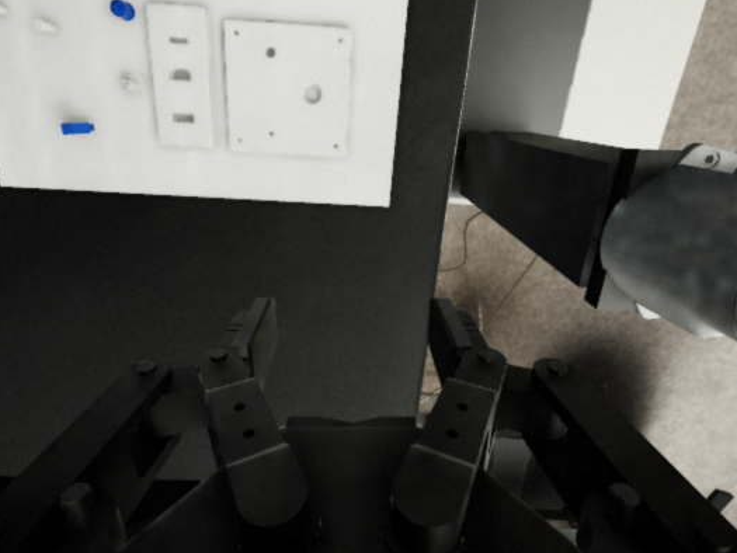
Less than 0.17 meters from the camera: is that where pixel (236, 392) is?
Yes
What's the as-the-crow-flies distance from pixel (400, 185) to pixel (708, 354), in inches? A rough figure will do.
65 inches
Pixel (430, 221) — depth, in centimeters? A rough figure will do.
44 centimeters
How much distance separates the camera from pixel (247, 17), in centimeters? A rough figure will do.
35 centimeters
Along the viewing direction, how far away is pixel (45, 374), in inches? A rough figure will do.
19 inches
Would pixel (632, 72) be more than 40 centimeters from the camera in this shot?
Yes
